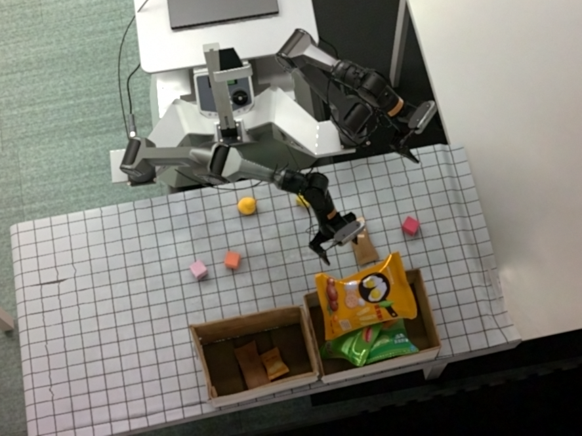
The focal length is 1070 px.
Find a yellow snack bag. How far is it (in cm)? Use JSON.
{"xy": [365, 303], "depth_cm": 264.6}
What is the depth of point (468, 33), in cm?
318.0
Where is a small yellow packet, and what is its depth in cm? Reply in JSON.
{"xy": [275, 370], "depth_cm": 277.7}
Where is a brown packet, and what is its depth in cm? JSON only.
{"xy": [254, 379], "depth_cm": 277.4}
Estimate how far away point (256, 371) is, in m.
2.780
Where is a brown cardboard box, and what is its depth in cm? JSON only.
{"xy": [297, 358], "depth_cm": 280.0}
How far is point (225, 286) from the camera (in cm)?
289.8
